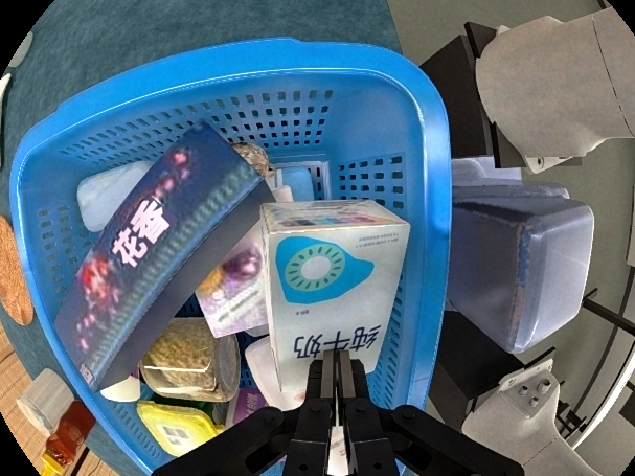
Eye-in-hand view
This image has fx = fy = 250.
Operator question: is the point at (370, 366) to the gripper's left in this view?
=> no
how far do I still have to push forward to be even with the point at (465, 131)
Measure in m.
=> approximately 0.162 meters
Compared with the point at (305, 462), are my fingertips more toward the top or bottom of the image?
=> top
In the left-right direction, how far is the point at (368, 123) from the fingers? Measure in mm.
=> 18 millimeters to the right
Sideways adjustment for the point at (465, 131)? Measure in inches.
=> 5.9 inches to the right
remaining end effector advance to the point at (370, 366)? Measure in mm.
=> approximately 23 millimeters
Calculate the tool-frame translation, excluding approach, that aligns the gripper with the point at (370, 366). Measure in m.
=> 0.023 meters to the right; 0.019 meters down
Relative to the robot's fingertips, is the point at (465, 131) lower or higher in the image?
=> higher
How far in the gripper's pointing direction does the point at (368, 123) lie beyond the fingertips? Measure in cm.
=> approximately 3.6 centimeters
